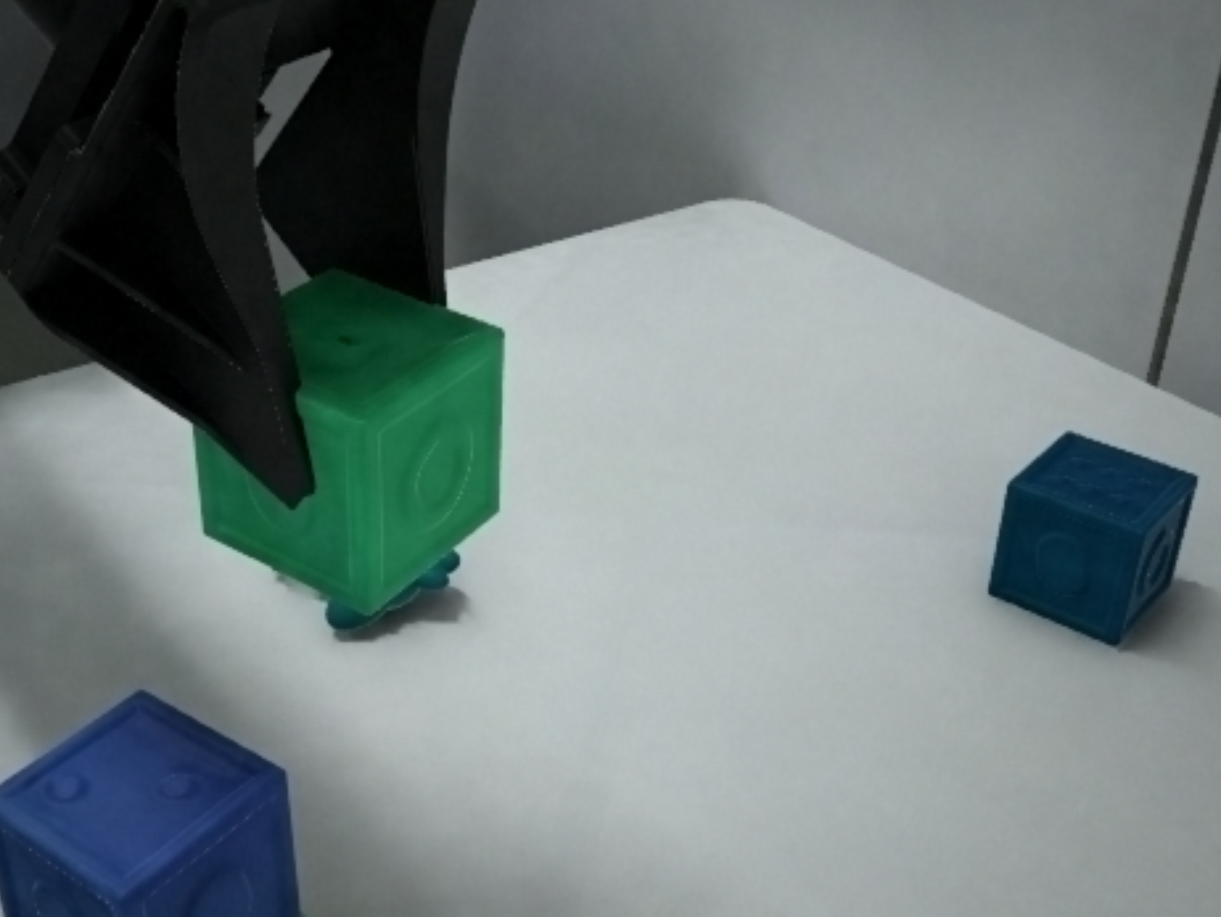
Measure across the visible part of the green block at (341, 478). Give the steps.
Real size ≈ 7.2 cm
Opposite edges: (292, 578), (427, 304)
Apparent size = sqrt((427 - 292)^2 + (578 - 304)^2) = 305 px
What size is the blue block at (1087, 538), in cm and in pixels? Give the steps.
Real size ≈ 7.4 cm
Opposite edges: (1058, 623), (1118, 449)
Apparent size = sqrt((1118 - 1058)^2 + (623 - 449)^2) = 184 px
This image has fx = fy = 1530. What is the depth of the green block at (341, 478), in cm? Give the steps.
Distance from the camera = focal length * real size / apparent size = 1530 * 7.2 / 305 = 36.1 cm
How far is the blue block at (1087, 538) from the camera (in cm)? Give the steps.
Distance from the camera = focal length * real size / apparent size = 1530 * 7.4 / 184 = 61.5 cm
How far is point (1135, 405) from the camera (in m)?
0.750
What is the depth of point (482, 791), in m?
0.522
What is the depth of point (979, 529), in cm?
65.7
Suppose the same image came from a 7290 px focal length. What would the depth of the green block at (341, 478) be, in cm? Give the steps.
Distance from the camera = focal length * real size / apparent size = 7290 * 7.2 / 305 = 172.1 cm
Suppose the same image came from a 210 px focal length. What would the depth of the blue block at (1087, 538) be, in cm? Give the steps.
Distance from the camera = focal length * real size / apparent size = 210 * 7.4 / 184 = 8.4 cm
